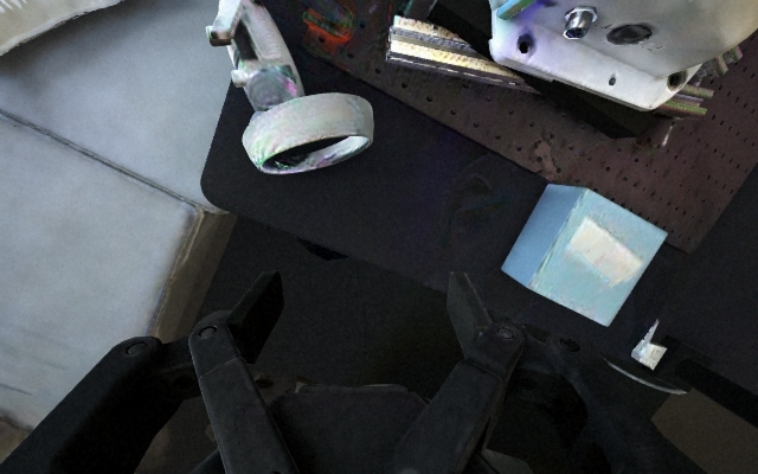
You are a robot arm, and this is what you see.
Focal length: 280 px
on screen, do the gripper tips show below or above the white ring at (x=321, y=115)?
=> Below.
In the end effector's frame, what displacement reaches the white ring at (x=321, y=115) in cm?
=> 2.9 cm to the left, 7.5 cm up, 6.3 cm forward.
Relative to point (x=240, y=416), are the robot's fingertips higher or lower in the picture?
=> Higher.
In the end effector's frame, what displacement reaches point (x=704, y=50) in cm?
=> 21.3 cm to the right, 11.3 cm up, 8.4 cm forward.
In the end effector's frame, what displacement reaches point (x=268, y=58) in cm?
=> 7.3 cm to the left, 11.2 cm up, 10.9 cm forward.
